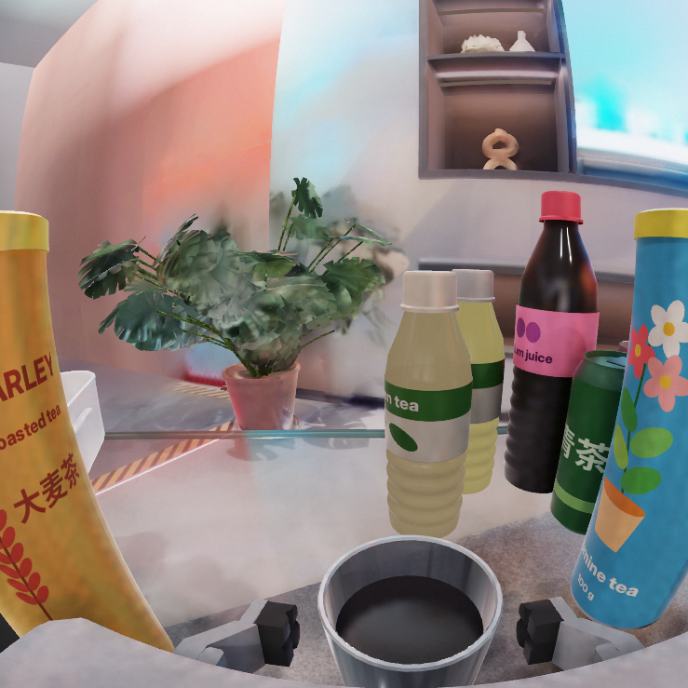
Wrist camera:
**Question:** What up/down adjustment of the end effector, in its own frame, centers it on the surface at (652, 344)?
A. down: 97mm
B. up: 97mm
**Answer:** B

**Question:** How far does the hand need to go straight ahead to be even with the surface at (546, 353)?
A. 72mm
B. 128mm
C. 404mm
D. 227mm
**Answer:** B

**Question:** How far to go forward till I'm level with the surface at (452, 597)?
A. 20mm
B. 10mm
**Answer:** A

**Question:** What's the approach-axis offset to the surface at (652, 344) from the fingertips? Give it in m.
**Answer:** 0.011m.

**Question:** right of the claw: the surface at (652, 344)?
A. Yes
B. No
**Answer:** A

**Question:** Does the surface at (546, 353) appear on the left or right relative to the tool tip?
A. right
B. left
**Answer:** A

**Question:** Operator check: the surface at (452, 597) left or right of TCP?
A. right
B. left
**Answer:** A

